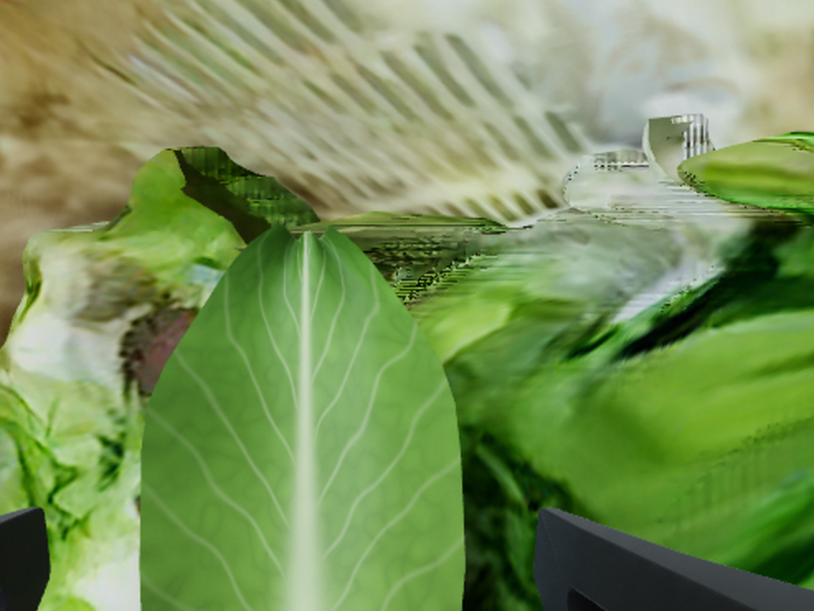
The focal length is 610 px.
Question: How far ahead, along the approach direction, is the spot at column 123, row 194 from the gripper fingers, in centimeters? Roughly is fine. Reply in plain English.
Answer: In the gripper's forward direction, the gap from the tips to the spot at column 123, row 194 measures 17 centimeters.

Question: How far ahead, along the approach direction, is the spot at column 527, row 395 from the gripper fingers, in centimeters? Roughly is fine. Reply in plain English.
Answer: In the gripper's forward direction, the gap from the tips to the spot at column 527, row 395 measures 6 centimeters.

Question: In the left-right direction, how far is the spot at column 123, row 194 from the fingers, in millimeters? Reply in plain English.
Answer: The side offset from the fingertips to the spot at column 123, row 194 works out to 82 millimeters to the left.

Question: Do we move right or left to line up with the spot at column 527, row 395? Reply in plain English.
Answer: Relative to my fingers, the spot at column 527, row 395 is on my right.

